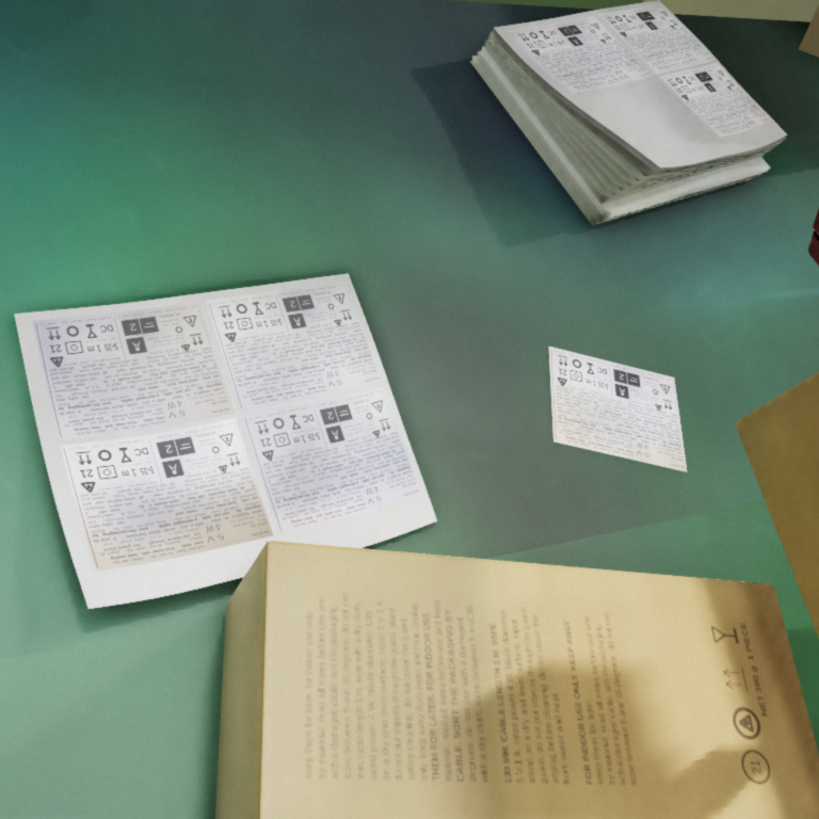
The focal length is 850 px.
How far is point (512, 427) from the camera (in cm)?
45.9
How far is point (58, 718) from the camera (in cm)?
33.4
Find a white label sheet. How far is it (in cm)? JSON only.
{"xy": [208, 574], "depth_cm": 36.6}
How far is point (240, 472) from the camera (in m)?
0.394
